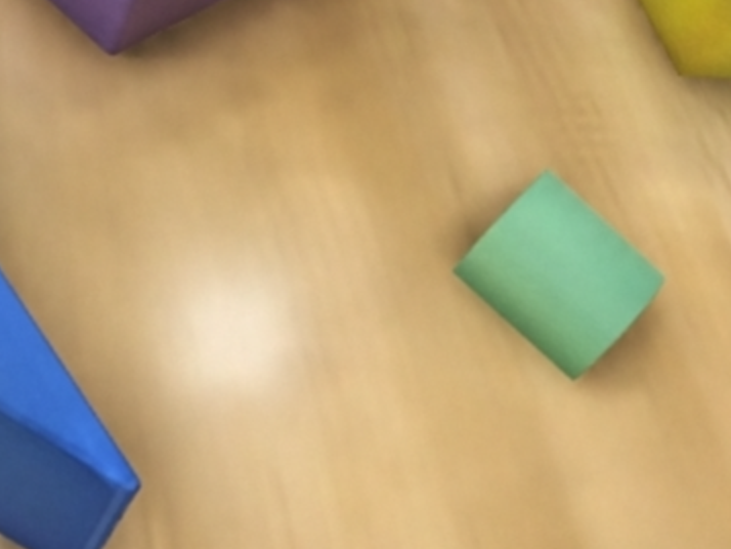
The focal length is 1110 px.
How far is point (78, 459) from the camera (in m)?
0.142
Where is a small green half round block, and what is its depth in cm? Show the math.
Location: (592, 298)
Edges: (499, 219), (624, 333)
Size in pixels = √((624 − 499)² + (333 − 219)²) = 169 px
Actual size ≈ 3.6 cm
Depth = focal length × actual size ÷ size in pixels = 1110 × 3.6 ÷ 169 = 23.6 cm
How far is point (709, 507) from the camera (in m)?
0.243
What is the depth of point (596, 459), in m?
0.234
